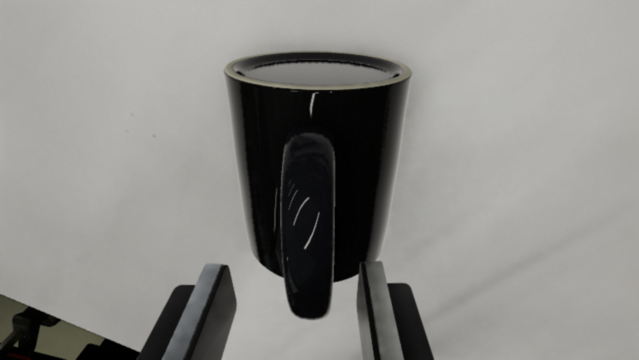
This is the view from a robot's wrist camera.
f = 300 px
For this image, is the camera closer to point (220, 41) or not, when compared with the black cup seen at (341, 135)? no
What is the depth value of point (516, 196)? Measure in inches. 8.0 in
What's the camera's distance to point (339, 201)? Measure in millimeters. 121 mm
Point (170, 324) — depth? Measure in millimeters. 72 mm
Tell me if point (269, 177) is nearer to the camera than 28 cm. yes
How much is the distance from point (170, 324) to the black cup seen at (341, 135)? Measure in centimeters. 7.6 cm
